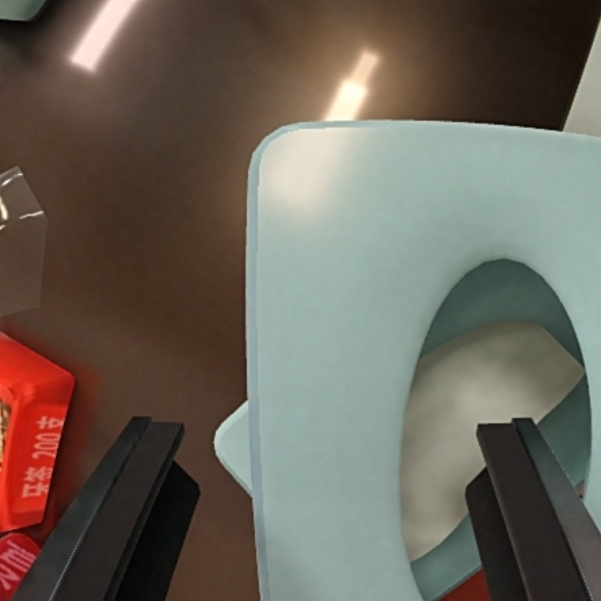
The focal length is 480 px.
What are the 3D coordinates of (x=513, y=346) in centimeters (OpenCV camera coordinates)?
(7.1, 1.4, 14.8)

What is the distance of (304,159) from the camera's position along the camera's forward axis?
97 mm

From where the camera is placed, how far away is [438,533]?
130mm

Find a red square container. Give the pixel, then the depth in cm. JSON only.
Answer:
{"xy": [18, 486], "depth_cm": 23.3}

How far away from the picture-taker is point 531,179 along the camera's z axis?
0.296 ft

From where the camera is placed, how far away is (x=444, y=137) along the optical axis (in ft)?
0.306

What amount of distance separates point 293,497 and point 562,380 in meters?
0.093

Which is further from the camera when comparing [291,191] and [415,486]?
[415,486]

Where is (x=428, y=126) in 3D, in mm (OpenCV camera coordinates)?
(26, -37, 94)

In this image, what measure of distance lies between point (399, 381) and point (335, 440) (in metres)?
0.018

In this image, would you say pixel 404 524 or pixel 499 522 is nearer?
pixel 499 522

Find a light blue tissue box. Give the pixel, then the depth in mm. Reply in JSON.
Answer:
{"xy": [334, 433], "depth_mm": 93}

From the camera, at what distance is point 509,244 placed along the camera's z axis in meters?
0.093

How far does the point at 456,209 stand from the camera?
0.093 meters

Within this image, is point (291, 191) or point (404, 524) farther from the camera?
point (404, 524)

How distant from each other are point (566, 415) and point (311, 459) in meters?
0.111

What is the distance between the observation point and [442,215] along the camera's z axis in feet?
0.305

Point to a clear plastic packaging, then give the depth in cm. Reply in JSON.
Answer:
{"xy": [7, 232], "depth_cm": 25.8}

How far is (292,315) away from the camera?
0.313 feet
